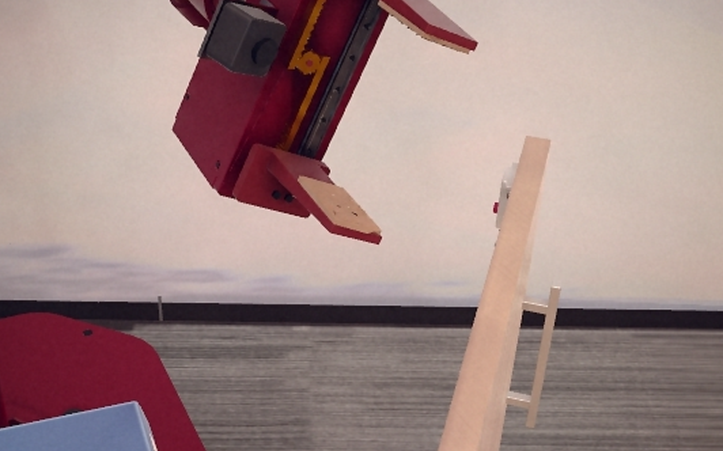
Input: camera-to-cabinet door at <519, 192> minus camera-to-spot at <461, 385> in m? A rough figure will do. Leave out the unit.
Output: 0.15
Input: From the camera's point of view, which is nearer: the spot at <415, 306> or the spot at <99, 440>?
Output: spot at <99, 440>
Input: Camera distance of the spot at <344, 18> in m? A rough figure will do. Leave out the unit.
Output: 0.48
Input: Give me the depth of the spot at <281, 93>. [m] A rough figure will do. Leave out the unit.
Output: 0.48
